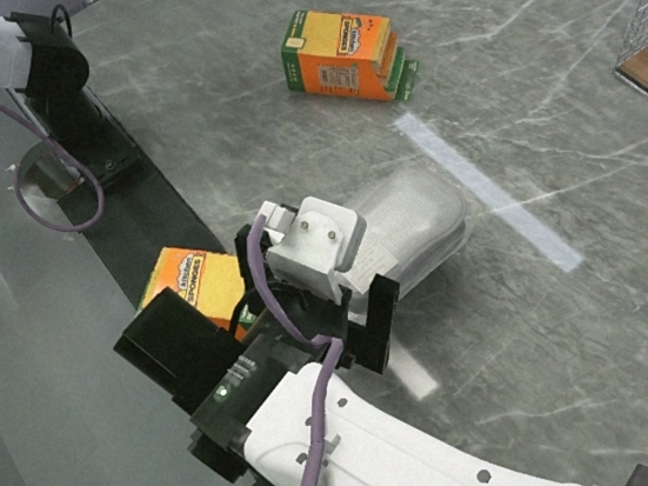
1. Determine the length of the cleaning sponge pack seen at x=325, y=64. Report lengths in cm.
18.2 cm.
